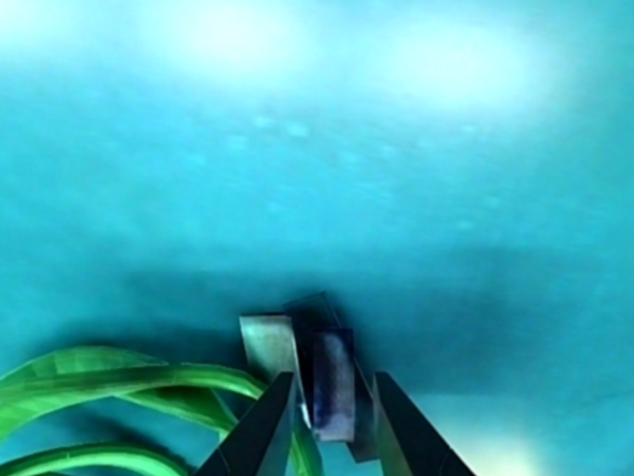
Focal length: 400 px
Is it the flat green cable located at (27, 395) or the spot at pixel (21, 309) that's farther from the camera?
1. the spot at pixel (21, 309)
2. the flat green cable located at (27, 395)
1. the spot at pixel (21, 309)
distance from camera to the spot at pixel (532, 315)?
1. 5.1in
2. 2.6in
1. 5.1in
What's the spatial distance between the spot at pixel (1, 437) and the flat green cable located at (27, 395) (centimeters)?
1.6cm.
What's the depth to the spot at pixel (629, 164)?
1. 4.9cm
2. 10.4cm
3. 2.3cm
2. 10.4cm
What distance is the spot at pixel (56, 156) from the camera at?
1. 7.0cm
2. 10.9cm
2. 10.9cm
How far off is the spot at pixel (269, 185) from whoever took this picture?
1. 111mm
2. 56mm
1. 111mm
